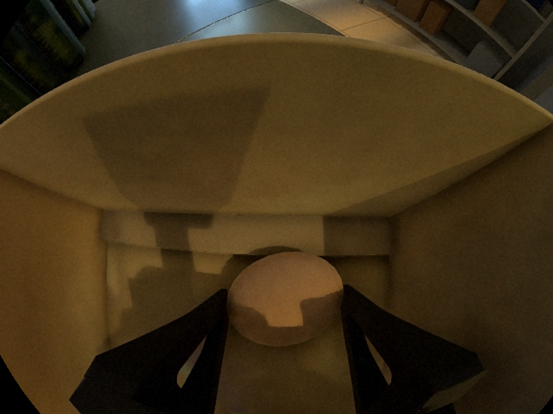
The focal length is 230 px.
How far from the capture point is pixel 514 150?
0.124 feet

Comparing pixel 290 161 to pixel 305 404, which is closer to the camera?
pixel 290 161

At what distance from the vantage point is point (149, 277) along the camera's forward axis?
13.4 centimetres

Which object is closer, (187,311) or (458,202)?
(458,202)

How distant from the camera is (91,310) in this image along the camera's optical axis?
113 mm

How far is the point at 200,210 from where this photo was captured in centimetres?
12.4

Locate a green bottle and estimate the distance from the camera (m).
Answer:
(81, 52), 0.230 m

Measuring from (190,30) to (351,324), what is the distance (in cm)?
37.2

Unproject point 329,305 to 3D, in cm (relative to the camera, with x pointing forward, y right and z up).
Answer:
(9.1, 2.3, -4.4)

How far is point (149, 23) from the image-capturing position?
0.828 feet

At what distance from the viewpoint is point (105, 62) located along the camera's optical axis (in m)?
0.23

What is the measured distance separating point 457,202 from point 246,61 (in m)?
0.09

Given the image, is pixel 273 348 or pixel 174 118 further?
pixel 273 348

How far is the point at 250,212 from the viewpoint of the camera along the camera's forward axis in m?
0.13

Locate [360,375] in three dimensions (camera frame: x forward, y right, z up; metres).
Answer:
(0.072, 0.034, -0.072)

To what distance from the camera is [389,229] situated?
0.409 ft

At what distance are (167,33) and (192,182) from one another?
32.3cm

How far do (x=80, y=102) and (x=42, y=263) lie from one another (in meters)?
0.12
